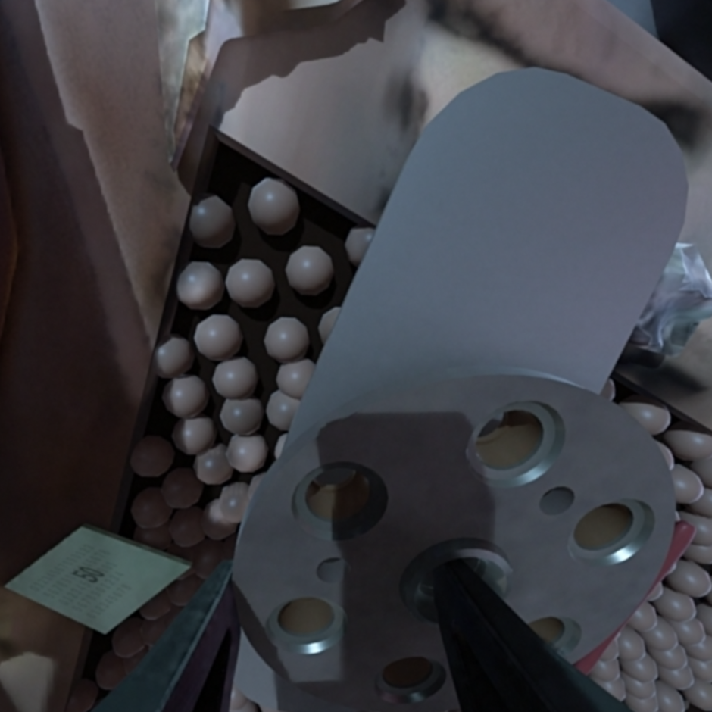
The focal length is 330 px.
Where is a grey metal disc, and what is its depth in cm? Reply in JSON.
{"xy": [571, 513], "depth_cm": 8.1}
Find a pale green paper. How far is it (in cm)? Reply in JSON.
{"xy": [94, 560], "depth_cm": 16.4}
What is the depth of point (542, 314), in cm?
10.0
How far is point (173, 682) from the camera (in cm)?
5.3
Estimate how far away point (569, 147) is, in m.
0.086
